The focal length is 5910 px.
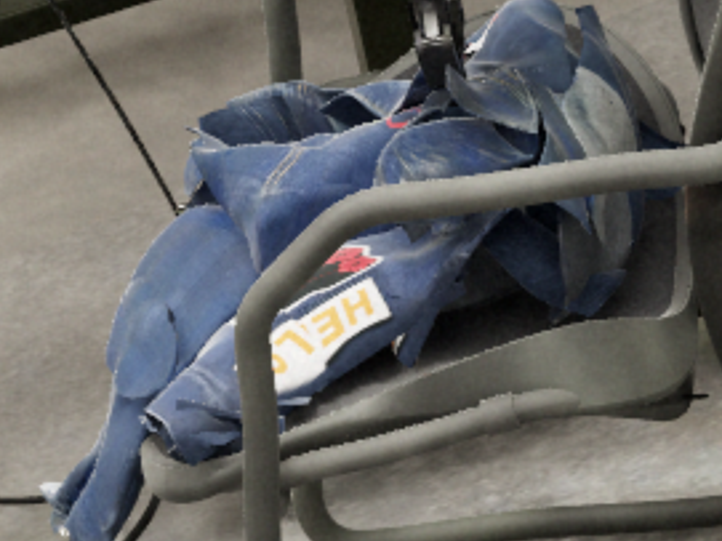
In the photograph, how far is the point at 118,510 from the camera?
451.9 centimetres

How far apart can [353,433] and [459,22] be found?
0.32 metres

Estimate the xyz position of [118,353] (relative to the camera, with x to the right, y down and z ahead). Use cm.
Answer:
(-18.7, 6.3, 455.7)

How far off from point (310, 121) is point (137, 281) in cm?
19.4

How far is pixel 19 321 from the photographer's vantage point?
216.09 inches

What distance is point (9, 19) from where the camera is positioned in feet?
19.08

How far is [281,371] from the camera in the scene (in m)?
4.35

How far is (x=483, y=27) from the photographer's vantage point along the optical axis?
4534mm

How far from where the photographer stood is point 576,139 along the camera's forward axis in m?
4.37

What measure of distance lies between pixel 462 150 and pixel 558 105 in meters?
0.12

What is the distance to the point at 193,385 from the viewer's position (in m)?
4.35

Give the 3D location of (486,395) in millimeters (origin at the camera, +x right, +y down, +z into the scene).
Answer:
(90, 90, 4260)

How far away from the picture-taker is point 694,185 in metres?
4.14

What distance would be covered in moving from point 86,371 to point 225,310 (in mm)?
904

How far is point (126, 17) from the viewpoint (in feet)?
19.63

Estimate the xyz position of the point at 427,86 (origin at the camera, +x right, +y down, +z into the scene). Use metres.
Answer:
(0.050, -0.138, 4.427)
